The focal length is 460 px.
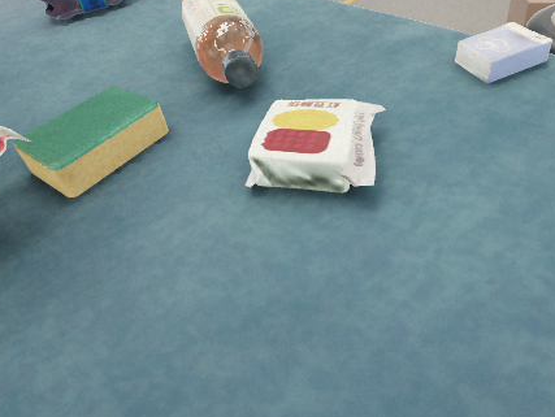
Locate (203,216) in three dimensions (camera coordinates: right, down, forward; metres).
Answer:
(-0.052, 0.005, 0.335)

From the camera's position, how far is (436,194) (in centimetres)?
31.4

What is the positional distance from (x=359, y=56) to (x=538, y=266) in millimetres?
292

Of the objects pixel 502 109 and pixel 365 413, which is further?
pixel 502 109

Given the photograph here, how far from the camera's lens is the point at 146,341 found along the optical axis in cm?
27.1

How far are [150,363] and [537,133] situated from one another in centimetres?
31.4

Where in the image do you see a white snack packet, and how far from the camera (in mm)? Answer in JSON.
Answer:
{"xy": [293, 142], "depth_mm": 330}

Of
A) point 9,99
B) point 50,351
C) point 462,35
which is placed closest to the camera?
point 50,351

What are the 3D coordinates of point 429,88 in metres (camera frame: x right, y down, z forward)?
(0.139, -0.109, 0.407)

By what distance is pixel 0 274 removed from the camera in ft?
1.07

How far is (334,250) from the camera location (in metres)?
0.29

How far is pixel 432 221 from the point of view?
29.7 centimetres

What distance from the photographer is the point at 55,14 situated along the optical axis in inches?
25.49

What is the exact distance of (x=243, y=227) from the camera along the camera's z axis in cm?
32.1

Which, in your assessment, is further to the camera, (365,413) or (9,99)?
(9,99)

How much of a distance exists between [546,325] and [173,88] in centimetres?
39.1

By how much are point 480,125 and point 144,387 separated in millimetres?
300

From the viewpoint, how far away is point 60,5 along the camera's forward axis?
640 millimetres
